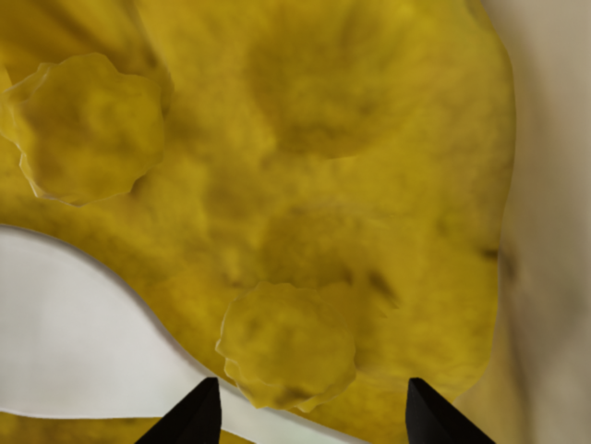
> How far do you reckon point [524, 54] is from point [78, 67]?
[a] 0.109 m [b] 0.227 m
a
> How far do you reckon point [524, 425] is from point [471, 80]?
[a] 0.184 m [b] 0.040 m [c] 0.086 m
c
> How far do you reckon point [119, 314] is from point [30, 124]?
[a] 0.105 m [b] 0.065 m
b
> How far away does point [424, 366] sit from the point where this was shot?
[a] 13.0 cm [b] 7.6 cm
a
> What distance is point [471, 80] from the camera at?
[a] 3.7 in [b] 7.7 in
a
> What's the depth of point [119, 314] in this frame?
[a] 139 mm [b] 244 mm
a
